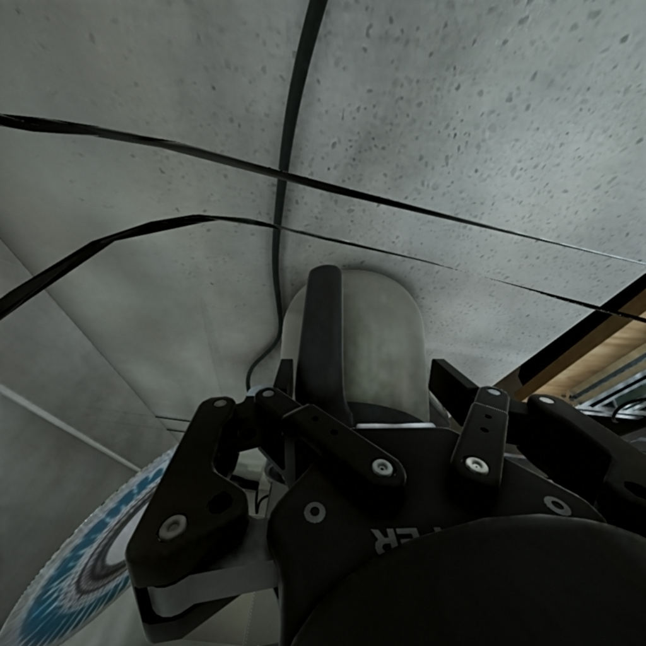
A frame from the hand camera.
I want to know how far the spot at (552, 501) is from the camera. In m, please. 0.065 m.
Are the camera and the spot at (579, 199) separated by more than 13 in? No.
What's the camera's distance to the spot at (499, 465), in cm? 6.8 cm.
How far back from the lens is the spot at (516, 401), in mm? 115 mm.
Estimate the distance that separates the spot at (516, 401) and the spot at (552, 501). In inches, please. 2.3 in.
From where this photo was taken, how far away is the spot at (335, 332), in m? 0.151 m.
